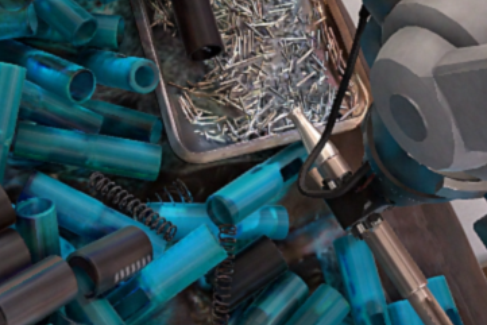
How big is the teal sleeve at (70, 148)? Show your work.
Real span ≈ 11.6 cm
Edges: (16, 139), (160, 163)
Span in pixels = √((160 − 16)² + (163 − 139)²) = 146 px
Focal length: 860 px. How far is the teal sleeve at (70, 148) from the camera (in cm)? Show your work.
Distance from the camera = focal length × real span / span in pixels = 860 × 11.6 / 146 = 68.3 cm
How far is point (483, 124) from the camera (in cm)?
31.2
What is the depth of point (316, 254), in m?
0.716
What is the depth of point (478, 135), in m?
0.319
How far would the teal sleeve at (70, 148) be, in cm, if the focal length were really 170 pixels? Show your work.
Distance from the camera = focal length × real span / span in pixels = 170 × 11.6 / 146 = 13.5 cm
